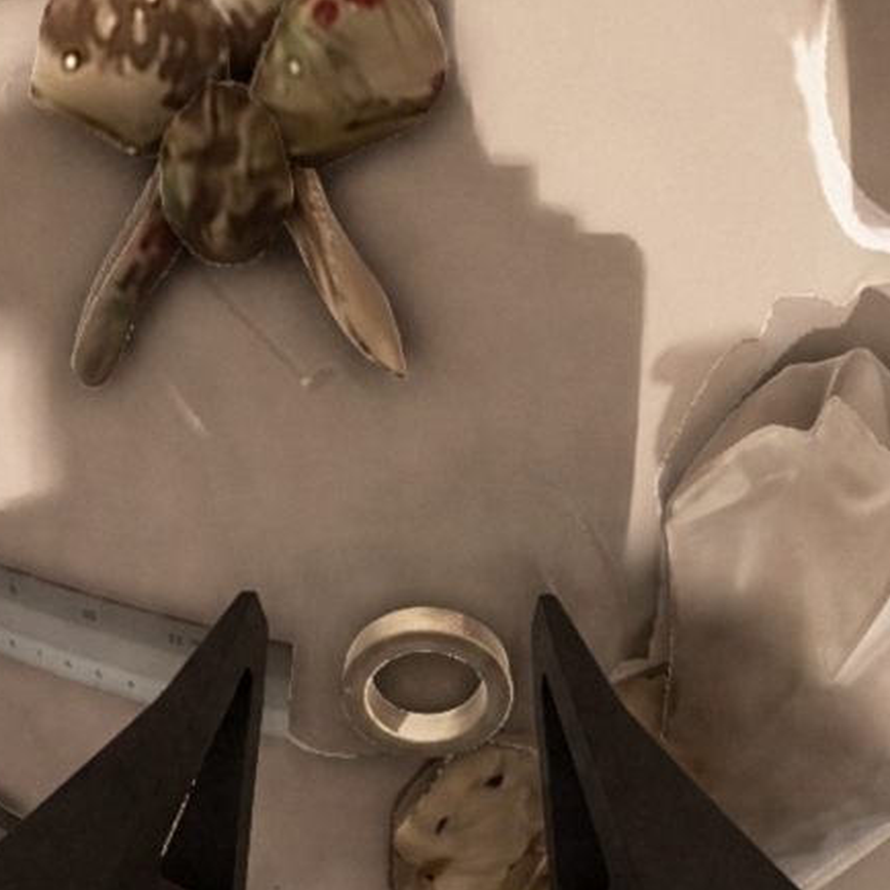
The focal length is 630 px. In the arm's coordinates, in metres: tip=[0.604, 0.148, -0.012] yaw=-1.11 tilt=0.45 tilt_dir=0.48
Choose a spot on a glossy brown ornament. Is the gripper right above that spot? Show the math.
Glossy brown ornament: at (384, 62)
Where the gripper would land: (402, 565)
Error right in the image ≈ -0.002 m
Error up in the image ≈ 0.108 m
Image right, in the arm's axes = (cos(yaw), sin(yaw)) = (cos(-1.11), sin(-1.11)) = (0.445, -0.896)
Image up, in the arm's axes = (-sin(yaw), cos(yaw)) = (0.896, 0.445)
Move = error right × image right + error up × image up = -0.002 × (0.445, -0.896) + 0.108 × (0.896, 0.445) = (0.096, 0.050) m
Goal = tip + move = (0.604, 0.148) + (0.096, 0.050) = (0.700, 0.198) m
Length of the move = √(0.096² + 0.050²) = 0.108 m
Lined up (within 0.02 m)? 0.108 ≥ 0.02, so no
